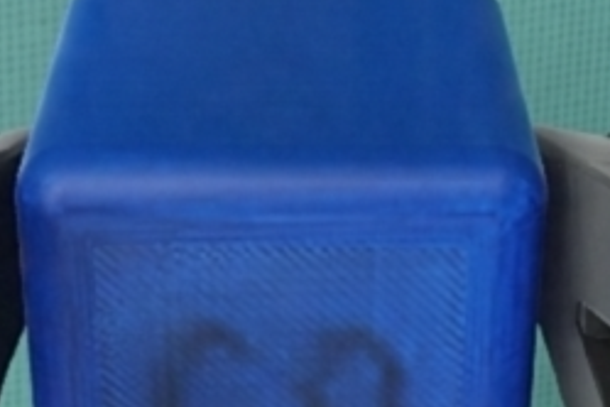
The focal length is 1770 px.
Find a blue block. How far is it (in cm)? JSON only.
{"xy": [219, 263], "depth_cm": 13.3}
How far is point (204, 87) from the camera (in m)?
0.143
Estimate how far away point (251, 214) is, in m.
0.132
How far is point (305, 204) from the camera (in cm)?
13.1
